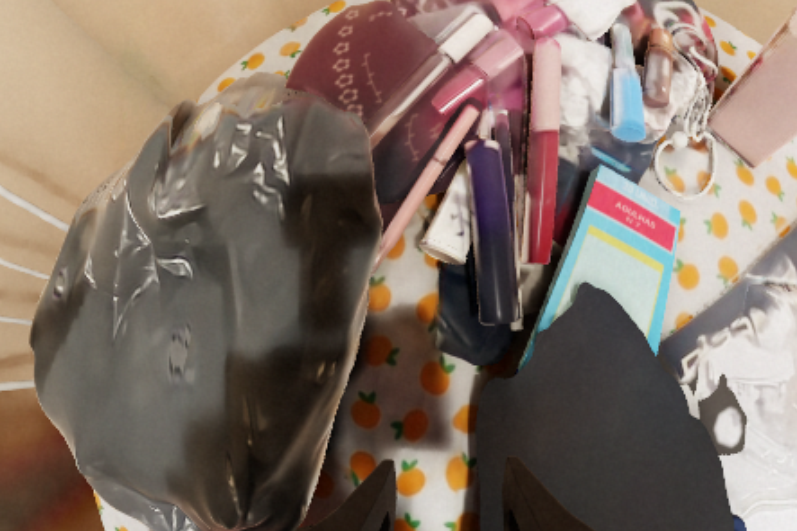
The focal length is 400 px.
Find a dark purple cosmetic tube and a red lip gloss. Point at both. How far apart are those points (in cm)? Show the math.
Dark purple cosmetic tube: at (492, 263), depth ~ 19.9 cm
Red lip gloss: at (538, 242), depth ~ 20.7 cm
Offset in the image plane ~ 2.9 cm
Depth offset = 20.7 - 19.9 = 0.8 cm
Straight-line distance = sqrt(offset in the image plane**2 + depth offset**2) = sqrt(2.9**2 + 0.8**2) = 3.0 cm
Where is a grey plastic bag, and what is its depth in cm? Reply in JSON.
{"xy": [159, 377], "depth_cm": 16.8}
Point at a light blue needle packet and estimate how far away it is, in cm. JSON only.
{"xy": [625, 229], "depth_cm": 20.6}
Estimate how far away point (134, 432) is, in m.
0.155
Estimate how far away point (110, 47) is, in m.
0.693
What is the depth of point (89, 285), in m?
0.187
